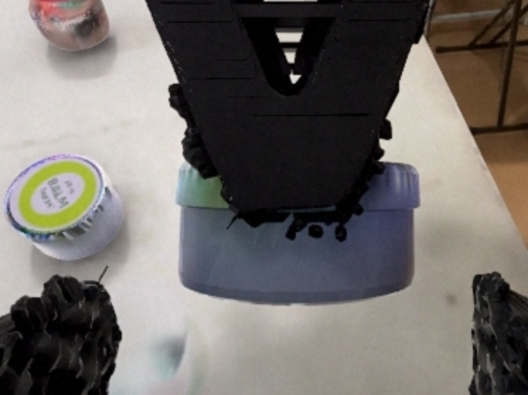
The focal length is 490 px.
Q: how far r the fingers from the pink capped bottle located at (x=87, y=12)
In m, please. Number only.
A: 0.254
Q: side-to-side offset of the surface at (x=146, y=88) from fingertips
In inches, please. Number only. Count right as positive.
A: -3.8
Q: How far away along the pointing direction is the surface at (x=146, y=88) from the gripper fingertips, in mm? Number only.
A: 203
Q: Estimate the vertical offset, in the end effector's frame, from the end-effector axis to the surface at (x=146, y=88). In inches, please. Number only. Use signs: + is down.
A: 0.7
